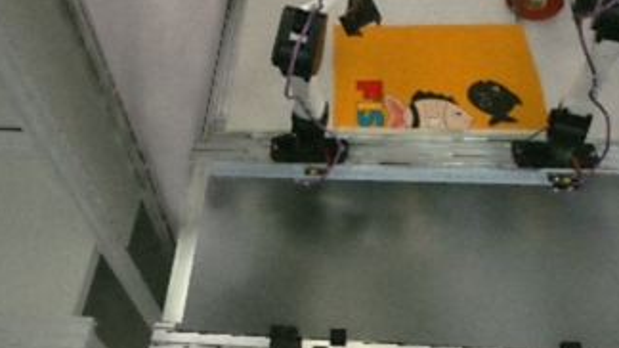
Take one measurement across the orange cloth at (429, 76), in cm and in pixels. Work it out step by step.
Real size: about 57.1 cm
Edges: (334, 76), (538, 76)
Size in pixels = 538 - 334 = 204 px
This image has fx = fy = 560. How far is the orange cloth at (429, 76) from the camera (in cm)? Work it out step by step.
Depth = focal length * real size / size in pixels = 560 * 57.1 / 204 = 156.7 cm
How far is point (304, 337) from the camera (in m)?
1.185
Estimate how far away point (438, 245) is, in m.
1.283
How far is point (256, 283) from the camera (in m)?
1.257
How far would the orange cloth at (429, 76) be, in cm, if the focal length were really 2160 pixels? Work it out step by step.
Depth = focal length * real size / size in pixels = 2160 * 57.1 / 204 = 604.6 cm
